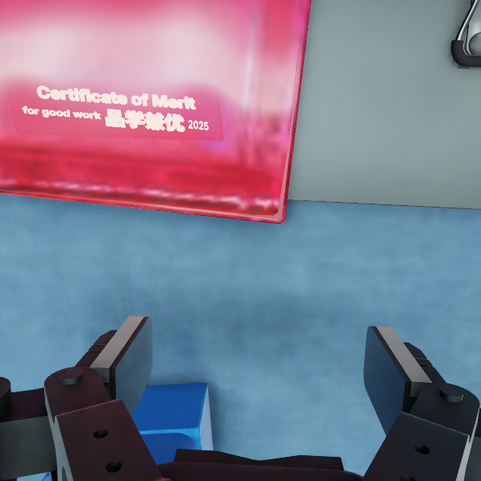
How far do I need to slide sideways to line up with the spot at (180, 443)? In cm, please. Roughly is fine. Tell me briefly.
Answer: Approximately 3 centimeters left.
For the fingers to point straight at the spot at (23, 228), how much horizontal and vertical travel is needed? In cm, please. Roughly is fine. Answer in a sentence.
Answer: Jog 11 centimeters left and 3 centimeters up.
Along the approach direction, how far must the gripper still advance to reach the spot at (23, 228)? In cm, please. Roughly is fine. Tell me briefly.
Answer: 6 centimeters.
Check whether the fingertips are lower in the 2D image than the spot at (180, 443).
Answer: No.
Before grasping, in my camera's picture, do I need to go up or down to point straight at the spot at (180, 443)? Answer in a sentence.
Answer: It has to go down to point at the spot at (180, 443).
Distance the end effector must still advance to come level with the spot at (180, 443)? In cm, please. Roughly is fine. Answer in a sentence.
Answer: The spot at (180, 443) is 2 centimeters ahead.
